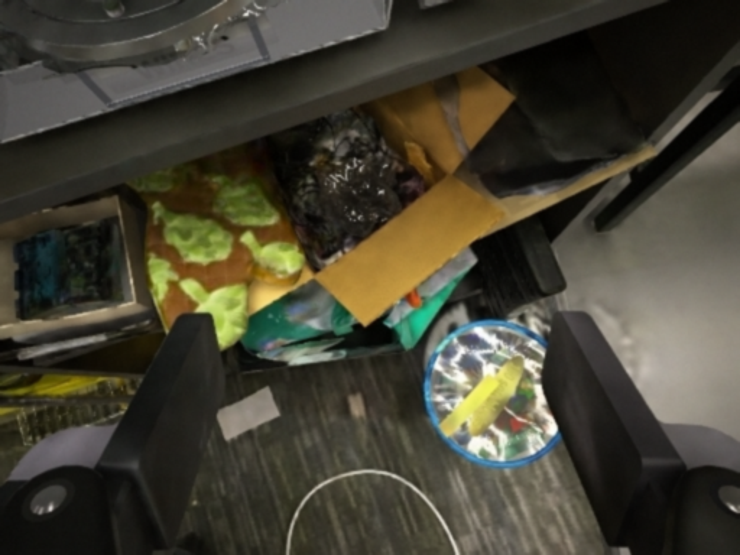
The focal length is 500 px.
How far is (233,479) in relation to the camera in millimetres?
1339

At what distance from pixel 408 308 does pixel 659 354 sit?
805mm

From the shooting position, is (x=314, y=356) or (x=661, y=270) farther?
(x=661, y=270)

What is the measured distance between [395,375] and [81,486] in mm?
1323

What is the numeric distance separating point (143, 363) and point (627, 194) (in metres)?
1.13

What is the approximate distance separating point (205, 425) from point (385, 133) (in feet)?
2.03

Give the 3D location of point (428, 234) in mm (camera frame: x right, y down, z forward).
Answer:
(64, -47, 547)

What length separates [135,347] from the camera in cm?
100.0

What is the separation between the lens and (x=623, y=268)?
4.479 feet

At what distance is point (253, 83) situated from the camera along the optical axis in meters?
0.33

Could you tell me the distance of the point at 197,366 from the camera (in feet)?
0.30

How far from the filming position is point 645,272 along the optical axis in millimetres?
1357

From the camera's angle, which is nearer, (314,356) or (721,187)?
(314,356)

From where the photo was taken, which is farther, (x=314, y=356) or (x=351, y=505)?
(x=351, y=505)

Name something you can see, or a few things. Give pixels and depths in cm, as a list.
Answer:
- black flat bag [565, 83]: 58.8 cm

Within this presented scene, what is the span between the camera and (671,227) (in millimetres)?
1378

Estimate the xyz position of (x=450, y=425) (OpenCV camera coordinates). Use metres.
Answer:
(0.163, 0.301, 1.014)

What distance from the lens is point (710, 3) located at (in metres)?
0.44
